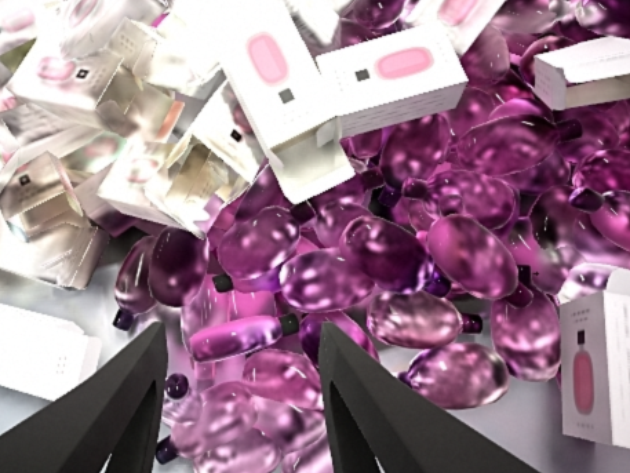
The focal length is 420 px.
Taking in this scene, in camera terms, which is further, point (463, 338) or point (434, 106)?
point (463, 338)

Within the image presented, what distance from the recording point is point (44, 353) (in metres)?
0.264

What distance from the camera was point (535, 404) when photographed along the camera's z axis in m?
0.309

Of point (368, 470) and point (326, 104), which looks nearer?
point (368, 470)

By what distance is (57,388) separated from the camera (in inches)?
10.32

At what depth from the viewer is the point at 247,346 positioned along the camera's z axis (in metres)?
0.265

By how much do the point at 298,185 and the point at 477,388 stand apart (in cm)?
17.0

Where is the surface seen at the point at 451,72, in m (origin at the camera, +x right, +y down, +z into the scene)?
(0.076, -0.097, 0.258)

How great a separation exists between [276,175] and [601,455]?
0.267 m

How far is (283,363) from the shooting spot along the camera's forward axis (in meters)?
0.286

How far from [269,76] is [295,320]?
158 mm

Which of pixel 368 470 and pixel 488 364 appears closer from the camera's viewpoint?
pixel 368 470

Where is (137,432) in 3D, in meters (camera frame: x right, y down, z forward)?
(-0.041, 0.044, 0.090)

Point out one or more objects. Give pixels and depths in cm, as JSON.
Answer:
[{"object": "pink bottle", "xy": [439, 317], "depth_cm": 30.2}, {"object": "white box", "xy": [619, 388], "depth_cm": 24.9}]

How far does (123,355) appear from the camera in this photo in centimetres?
8.2

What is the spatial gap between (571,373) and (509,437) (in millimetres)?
58

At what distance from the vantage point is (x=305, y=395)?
0.921 feet

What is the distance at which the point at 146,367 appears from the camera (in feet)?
0.282
